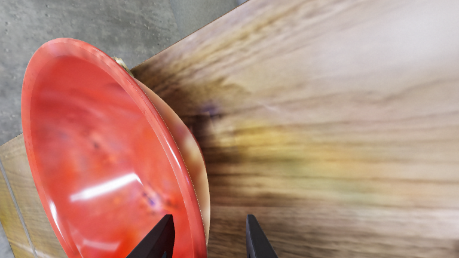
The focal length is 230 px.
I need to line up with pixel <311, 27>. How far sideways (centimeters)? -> 4.4 cm to the right
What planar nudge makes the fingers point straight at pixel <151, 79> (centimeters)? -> 4.6 cm to the left; 4.3 cm up
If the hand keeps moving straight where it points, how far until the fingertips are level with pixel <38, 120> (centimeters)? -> approximately 6.6 cm
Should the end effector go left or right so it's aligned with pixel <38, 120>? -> left
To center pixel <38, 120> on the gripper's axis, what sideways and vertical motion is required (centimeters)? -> 12.0 cm to the left; 2.1 cm up
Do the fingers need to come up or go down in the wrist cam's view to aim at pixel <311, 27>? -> up
